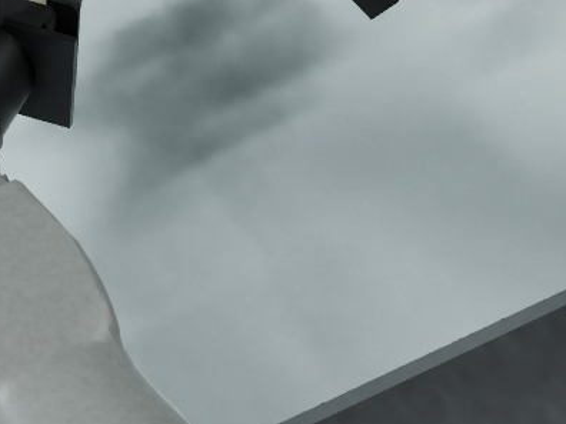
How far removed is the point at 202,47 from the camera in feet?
4.138

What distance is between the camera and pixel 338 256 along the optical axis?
3.867 feet

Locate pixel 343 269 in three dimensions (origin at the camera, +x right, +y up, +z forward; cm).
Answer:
(3.8, -3.6, 117.4)

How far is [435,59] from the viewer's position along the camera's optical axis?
1264 millimetres

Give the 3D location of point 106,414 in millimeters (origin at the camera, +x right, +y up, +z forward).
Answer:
(-83, -95, 868)

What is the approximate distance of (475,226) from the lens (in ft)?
3.919

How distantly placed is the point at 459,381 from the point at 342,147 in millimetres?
853

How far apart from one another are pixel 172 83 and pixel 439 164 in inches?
7.38

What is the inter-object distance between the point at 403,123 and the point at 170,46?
168 millimetres

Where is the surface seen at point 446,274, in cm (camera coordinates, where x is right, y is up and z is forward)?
(10.4, -4.0, 117.5)

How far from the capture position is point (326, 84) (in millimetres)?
1249

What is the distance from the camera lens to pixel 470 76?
1257mm

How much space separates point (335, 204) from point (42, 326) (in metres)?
0.337

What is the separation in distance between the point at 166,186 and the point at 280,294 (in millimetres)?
108

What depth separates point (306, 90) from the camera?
4.087ft

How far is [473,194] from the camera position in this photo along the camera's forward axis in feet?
3.961

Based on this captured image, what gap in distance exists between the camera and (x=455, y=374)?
6.673 feet
